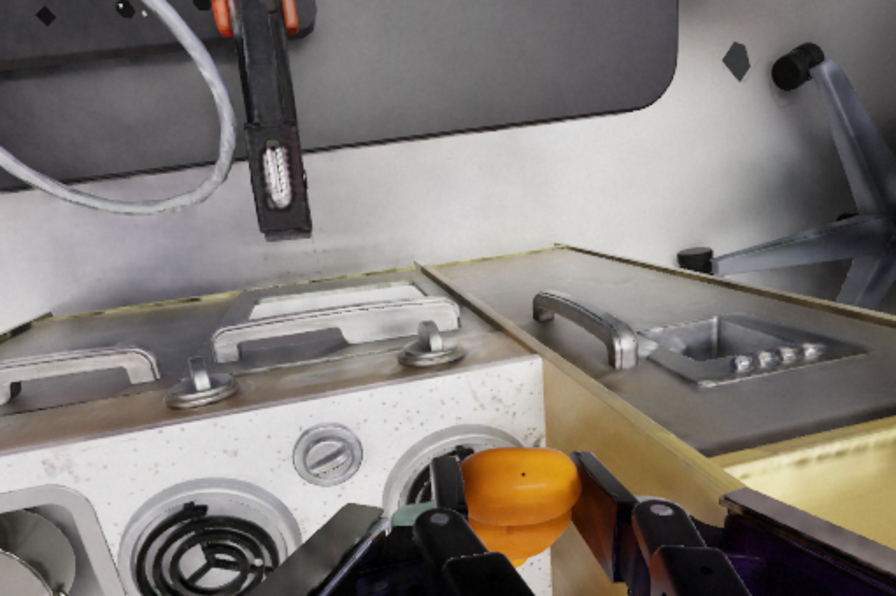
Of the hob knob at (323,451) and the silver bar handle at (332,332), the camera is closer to the hob knob.
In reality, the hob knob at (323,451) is 3.2 centimeters wide.
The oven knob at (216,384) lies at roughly 41.6 centimeters from the camera.
